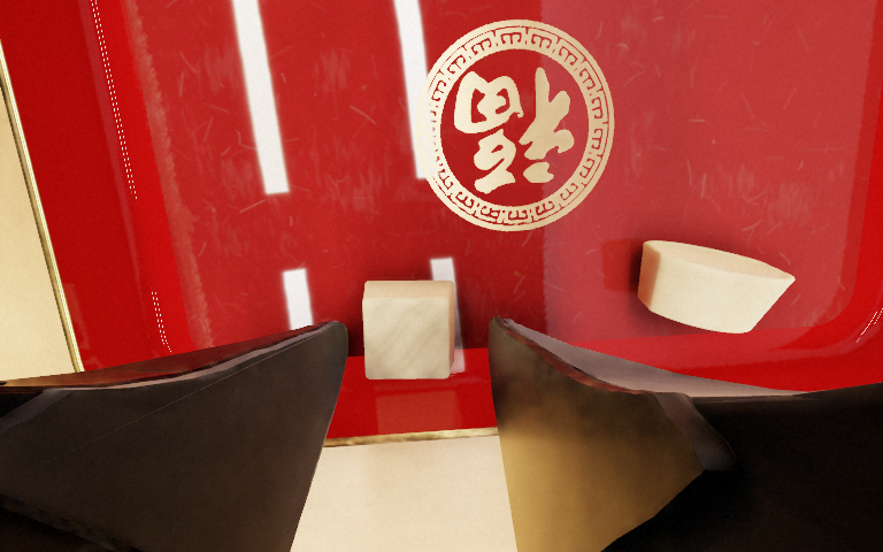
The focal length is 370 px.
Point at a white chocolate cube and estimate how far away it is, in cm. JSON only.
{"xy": [407, 320], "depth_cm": 9.8}
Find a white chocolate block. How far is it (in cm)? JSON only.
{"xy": [730, 289], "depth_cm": 8.7}
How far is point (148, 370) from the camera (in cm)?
4.6
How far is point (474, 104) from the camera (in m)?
0.103
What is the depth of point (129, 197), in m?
0.105
